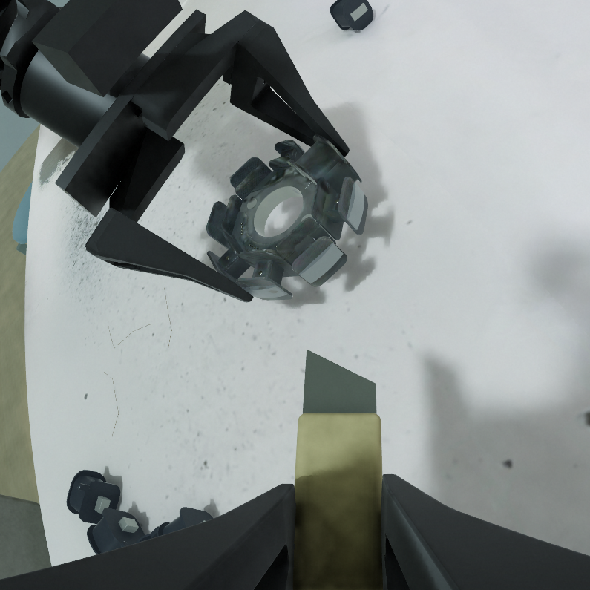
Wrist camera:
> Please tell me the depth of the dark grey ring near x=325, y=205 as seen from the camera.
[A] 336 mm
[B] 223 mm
[B]
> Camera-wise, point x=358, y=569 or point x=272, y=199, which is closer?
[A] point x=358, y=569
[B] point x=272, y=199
[A]
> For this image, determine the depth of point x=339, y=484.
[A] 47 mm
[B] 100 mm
[B]
